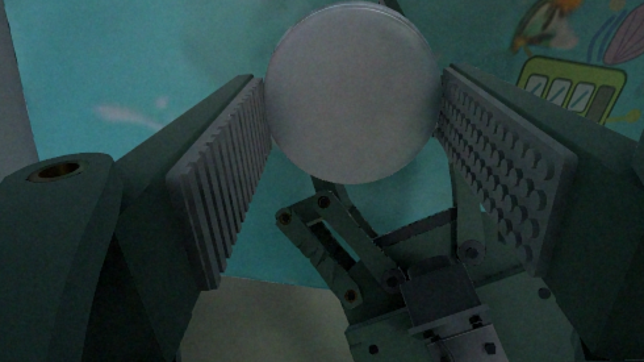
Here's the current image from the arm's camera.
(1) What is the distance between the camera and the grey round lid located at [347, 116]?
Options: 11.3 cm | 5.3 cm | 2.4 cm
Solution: 11.3 cm
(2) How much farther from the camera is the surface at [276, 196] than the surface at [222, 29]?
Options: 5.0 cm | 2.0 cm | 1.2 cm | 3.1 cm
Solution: 5.0 cm
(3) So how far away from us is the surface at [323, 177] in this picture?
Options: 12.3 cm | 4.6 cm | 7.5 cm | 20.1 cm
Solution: 12.3 cm
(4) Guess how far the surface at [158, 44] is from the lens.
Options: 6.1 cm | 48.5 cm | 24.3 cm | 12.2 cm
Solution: 24.3 cm
